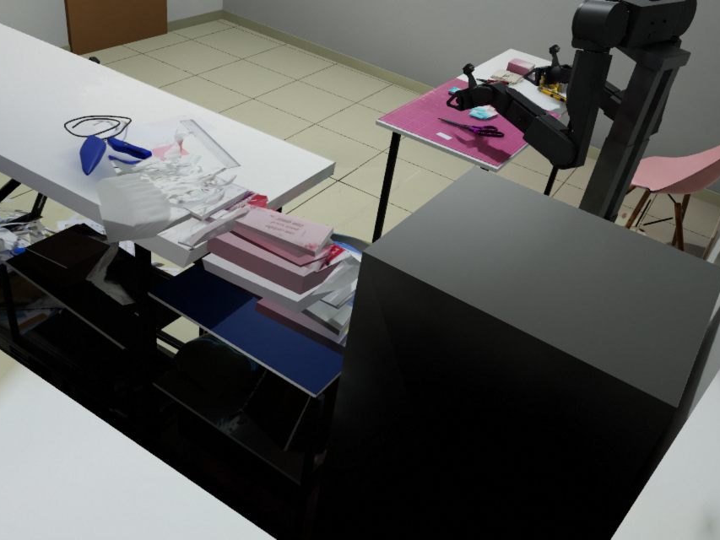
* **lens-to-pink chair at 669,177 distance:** 10 feet
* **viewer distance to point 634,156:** 7 feet
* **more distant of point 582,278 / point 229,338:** point 229,338
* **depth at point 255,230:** 5 feet
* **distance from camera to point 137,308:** 7 feet
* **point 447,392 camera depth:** 4 feet
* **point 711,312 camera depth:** 4 feet
